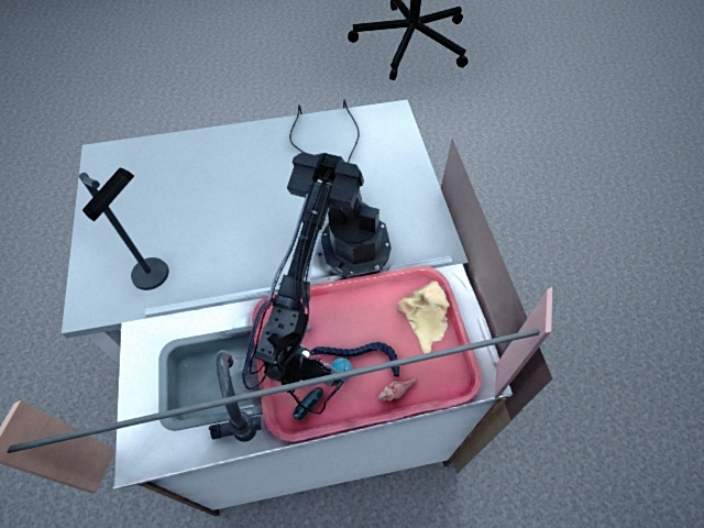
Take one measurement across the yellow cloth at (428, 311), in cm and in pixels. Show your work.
Real size ≈ 10.6 cm
Opposite edges: (416, 290), (443, 336)
Size in the image = √((443 − 416)² + (336 − 290)²) = 53 px
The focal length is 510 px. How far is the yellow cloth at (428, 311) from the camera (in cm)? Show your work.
Depth = focal length × real size / size in the image = 510 × 10.6 / 53 = 102.0 cm
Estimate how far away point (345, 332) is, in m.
1.01
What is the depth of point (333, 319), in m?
1.02
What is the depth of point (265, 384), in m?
0.94
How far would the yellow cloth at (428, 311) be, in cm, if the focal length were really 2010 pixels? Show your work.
Depth = focal length × real size / size in the image = 2010 × 10.6 / 53 = 402.0 cm
